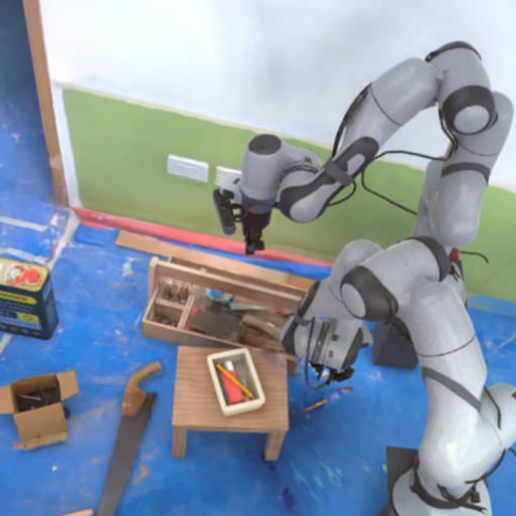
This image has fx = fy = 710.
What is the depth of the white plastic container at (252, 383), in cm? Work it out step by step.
Real span ≈ 16.9 cm
Edge pixels: (227, 351), (245, 411)
Span in the image = sqrt((245 - 227)^2 + (411 - 351)^2) = 63 px
Depth = focal length * real span / span in the image = 710 * 16.9 / 63 = 190.5 cm
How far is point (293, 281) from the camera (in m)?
2.323
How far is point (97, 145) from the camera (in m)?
2.131
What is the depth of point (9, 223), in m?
2.278
